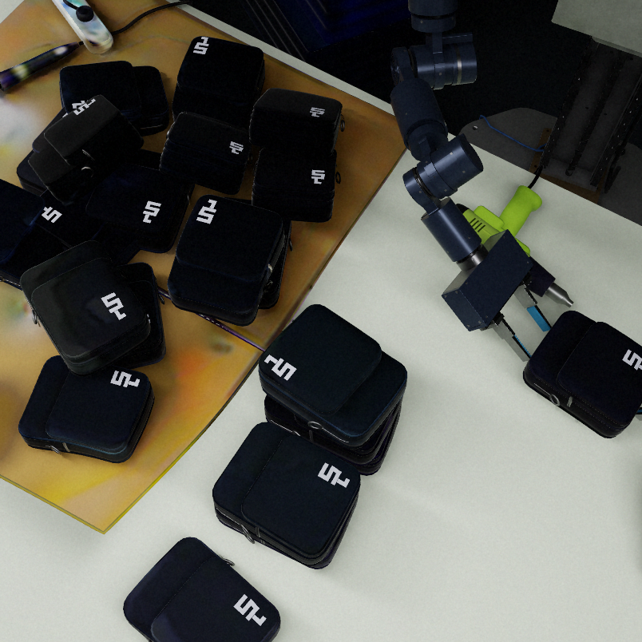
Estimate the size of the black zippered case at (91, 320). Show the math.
Real size ≈ 19.0 cm
Edge pixels: (57, 254), (113, 363)
Apparent size = √((113 - 57)² + (363 - 254)²) = 123 px
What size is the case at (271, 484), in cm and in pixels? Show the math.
Real size ≈ 17.8 cm
Edge pixels: (230, 461), (343, 525)
Apparent size = √((343 - 230)² + (525 - 461)²) = 130 px
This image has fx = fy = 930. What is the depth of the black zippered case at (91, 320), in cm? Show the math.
Depth = focal length · real size / apparent size = 930 · 19.0 / 123 = 143.7 cm
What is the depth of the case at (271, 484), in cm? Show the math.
Depth = focal length · real size / apparent size = 930 · 17.8 / 130 = 127.3 cm
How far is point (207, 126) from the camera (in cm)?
157.1
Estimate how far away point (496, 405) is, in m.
1.494
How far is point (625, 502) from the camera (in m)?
1.436
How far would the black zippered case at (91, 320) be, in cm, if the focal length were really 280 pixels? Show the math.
Depth = focal length · real size / apparent size = 280 · 19.0 / 123 = 43.3 cm
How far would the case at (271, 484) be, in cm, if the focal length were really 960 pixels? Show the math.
Depth = focal length · real size / apparent size = 960 · 17.8 / 130 = 131.4 cm
